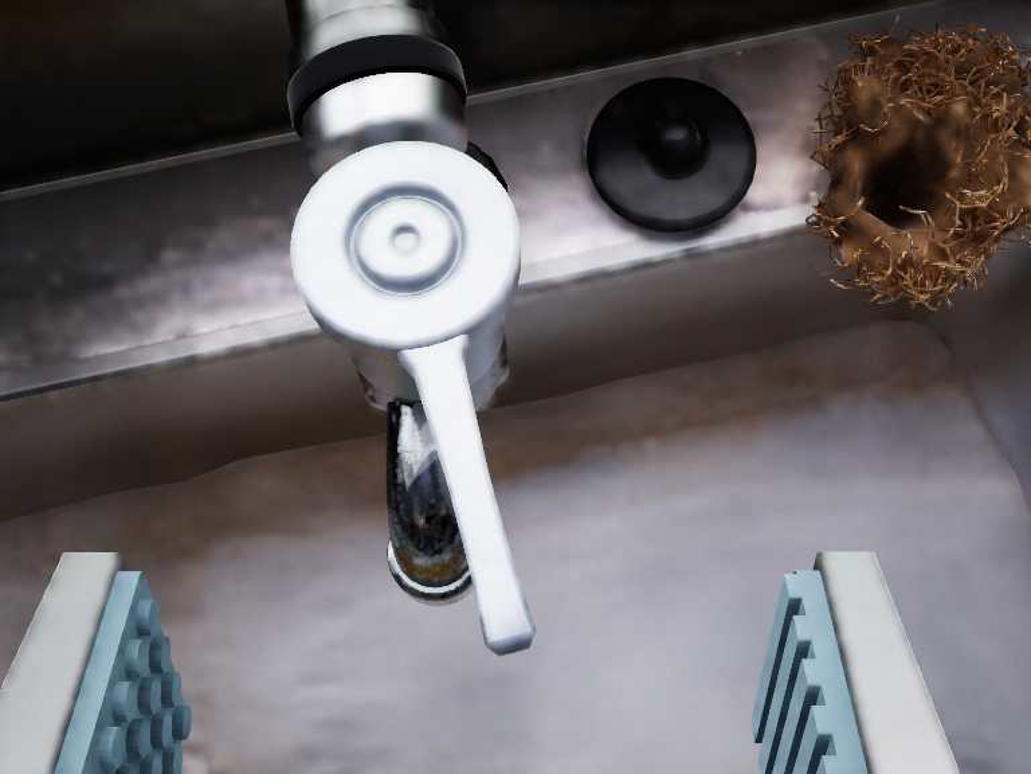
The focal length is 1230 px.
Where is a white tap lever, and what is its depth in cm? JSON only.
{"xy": [394, 284], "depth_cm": 15.0}
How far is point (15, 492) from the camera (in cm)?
40.8
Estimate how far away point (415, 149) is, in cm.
15.6
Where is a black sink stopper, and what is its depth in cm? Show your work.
Pixel: (662, 140)
Opposite edges: (586, 155), (756, 155)
Apparent span = 756 - 586 = 170 px
True span ~ 4.7 cm
Depth = focal length * true span / apparent span = 1230 * 4.7 / 170 = 34.0 cm
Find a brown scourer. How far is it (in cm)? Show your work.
Pixel: (939, 104)
Opposite edges: (913, 308), (931, 32)
Apparent span = sqrt((931 - 913)**2 + (308 - 32)**2) = 277 px
True span ~ 7.5 cm
Depth = focal length * true span / apparent span = 1230 * 7.5 / 277 = 33.3 cm
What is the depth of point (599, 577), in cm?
41.9
